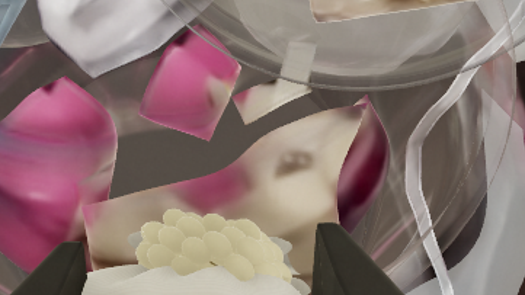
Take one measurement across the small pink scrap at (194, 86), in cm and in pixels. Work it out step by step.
Physical span ≈ 2.6 cm
Edge pixels: (155, 68), (228, 102)
Span in pixels = √((228 - 155)² + (102 - 68)²) = 81 px
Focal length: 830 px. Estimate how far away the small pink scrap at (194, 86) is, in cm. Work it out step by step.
Depth = focal length · physical span / span in pixels = 830 · 2.6 / 81 = 26.6 cm
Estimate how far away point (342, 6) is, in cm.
18.6
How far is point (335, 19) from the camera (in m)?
0.188
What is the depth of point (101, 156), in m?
0.243
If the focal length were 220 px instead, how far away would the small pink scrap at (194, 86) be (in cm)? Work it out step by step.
Depth = focal length · physical span / span in pixels = 220 · 2.6 / 81 = 7.1 cm
